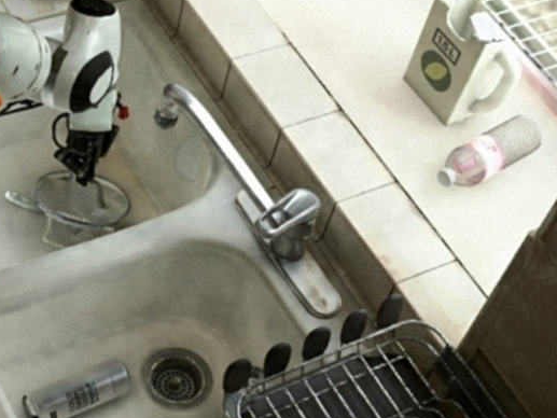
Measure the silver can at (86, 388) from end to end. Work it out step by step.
Physical size ≈ 16.3 cm
Opposite edges: (26, 414), (129, 370)
Apparent size = √((129 - 26)² + (414 - 370)²) = 112 px
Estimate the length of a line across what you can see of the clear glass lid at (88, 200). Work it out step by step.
Physical size ≈ 16.7 cm
Opposite edges: (33, 192), (131, 207)
Apparent size = √((131 - 33)² + (207 - 192)²) = 99 px
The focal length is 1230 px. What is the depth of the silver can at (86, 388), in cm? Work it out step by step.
Depth = focal length · physical size / apparent size = 1230 · 16.3 / 112 = 179.0 cm
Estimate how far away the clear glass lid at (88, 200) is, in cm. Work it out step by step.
Depth = focal length · physical size / apparent size = 1230 · 16.7 / 99 = 207.5 cm
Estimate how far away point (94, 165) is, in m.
2.045
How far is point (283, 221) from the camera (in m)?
1.732
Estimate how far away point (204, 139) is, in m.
1.929
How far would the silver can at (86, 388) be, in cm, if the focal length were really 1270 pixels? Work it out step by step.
Depth = focal length · physical size / apparent size = 1270 · 16.3 / 112 = 184.8 cm
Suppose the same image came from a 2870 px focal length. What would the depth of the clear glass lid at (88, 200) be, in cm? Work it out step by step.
Depth = focal length · physical size / apparent size = 2870 · 16.7 / 99 = 484.1 cm
